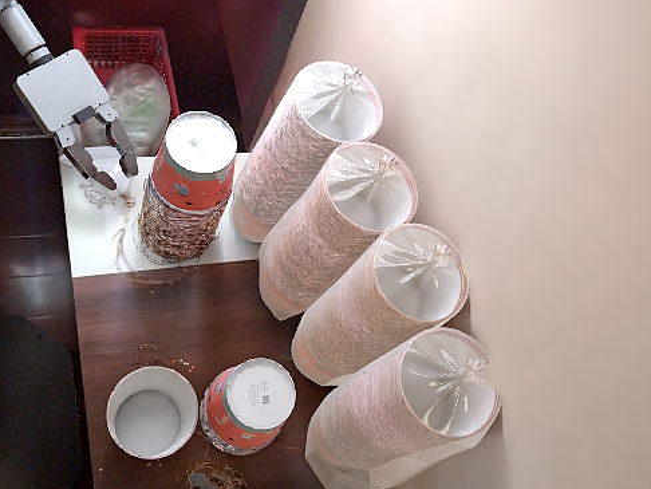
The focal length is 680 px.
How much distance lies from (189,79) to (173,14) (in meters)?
0.299

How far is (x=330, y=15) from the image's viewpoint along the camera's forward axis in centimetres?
158.8

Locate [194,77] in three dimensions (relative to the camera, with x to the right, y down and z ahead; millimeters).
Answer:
(-475, -609, 2456)

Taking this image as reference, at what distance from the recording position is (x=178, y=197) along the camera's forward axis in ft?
4.228

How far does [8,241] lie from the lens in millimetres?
2019

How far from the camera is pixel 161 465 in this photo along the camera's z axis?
52.63 inches

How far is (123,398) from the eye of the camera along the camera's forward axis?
1.339 m

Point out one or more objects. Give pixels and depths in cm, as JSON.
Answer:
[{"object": "stacked paper buckets", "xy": [204, 166], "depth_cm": 122.9}]

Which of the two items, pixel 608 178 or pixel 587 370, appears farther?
pixel 587 370

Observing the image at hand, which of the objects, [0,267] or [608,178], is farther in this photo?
[0,267]

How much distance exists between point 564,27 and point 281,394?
78.2cm

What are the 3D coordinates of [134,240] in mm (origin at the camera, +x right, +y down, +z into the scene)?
(-425, -9, 1502)

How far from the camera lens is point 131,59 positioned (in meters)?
1.930

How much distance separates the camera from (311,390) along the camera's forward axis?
1491mm

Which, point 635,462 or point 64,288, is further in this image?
point 64,288

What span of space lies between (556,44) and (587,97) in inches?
3.59

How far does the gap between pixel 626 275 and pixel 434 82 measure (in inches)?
20.03

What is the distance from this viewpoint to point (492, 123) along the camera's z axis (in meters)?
1.025
